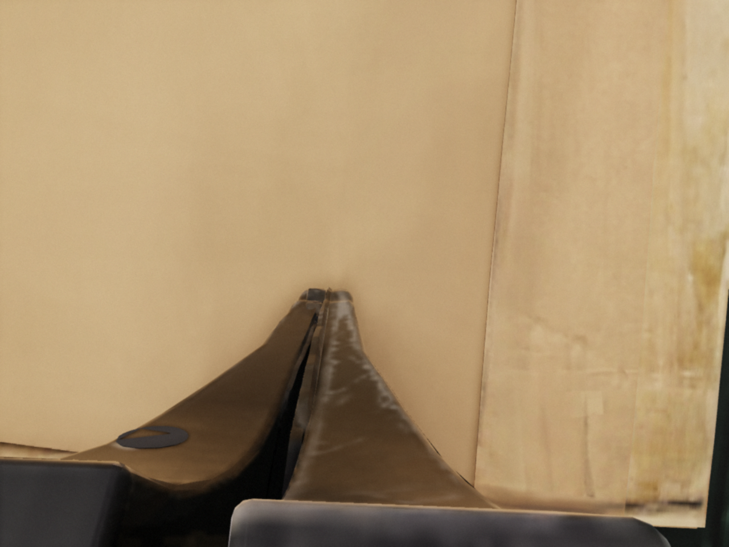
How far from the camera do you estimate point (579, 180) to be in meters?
0.162

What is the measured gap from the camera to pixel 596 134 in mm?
163

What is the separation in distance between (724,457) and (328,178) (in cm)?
18.2

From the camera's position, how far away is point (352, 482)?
62 mm

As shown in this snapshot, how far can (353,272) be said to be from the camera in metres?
0.163

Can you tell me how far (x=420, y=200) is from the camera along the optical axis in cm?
16.2

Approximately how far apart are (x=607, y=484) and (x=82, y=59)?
16.8cm

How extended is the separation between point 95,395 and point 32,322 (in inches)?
0.99

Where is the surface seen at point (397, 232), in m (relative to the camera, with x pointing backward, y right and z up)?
(-0.162, 0.008, 0.010)

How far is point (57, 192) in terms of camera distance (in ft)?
0.560

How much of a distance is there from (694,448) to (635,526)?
0.151 m

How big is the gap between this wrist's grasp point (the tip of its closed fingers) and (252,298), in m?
0.030

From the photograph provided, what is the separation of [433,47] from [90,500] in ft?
0.483

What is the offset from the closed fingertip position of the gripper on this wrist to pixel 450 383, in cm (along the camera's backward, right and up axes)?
(-1.7, 3.0, -2.5)

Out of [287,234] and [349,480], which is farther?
[287,234]

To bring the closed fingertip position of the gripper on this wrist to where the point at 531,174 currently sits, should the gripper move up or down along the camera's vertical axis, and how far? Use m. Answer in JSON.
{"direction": "up", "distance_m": 0.024}

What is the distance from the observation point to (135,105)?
16.9cm

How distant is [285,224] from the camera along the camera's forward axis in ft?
0.540

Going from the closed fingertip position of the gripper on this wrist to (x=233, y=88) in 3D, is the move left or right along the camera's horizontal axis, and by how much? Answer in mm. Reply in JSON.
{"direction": "left", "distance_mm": 23}

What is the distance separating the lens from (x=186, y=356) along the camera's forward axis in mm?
166

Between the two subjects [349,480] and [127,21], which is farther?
[127,21]

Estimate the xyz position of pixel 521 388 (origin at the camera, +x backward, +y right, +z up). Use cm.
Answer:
(-15.9, 3.7, -2.7)

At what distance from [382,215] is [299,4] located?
2.23 inches

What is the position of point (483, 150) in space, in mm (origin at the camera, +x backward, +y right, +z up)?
(-160, 28, 30)
